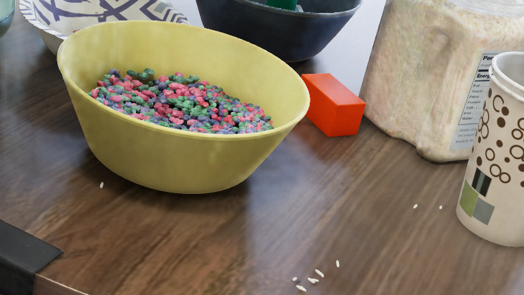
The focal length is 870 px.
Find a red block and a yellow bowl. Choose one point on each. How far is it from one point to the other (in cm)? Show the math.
Red block: at (346, 115), depth: about 70.7 cm
Yellow bowl: at (281, 89), depth: about 64.5 cm
Gap in the image plane: about 5.7 cm
Depth gap = 70.7 - 64.5 = 6.2 cm
Straight-line distance = sqrt(gap in the image plane^2 + depth gap^2) = sqrt(5.7^2 + 6.2^2) = 8.4 cm
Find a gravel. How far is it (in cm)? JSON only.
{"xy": [181, 93], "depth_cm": 66.1}
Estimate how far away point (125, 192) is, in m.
0.577
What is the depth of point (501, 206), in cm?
60.6
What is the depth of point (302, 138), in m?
0.700
